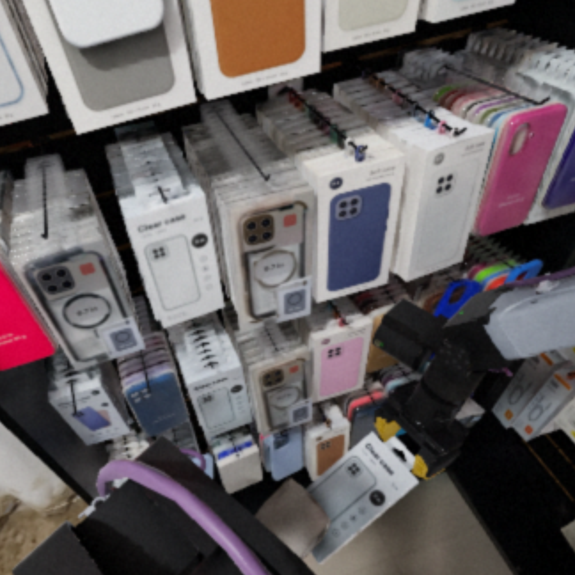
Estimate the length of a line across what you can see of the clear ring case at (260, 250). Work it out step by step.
Physical size ≈ 10.0 cm
Edge pixels: (231, 254), (312, 244)
Apparent size = √((312 - 231)² + (254 - 244)²) = 82 px
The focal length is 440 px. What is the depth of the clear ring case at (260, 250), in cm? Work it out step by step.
Distance = focal length × physical size / apparent size = 440 × 10.0 / 82 = 53.7 cm
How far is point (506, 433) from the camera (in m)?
1.281
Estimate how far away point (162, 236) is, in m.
0.498
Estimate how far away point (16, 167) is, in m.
0.612
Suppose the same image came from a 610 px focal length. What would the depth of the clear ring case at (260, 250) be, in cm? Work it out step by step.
Distance = focal length × physical size / apparent size = 610 × 10.0 / 82 = 74.4 cm
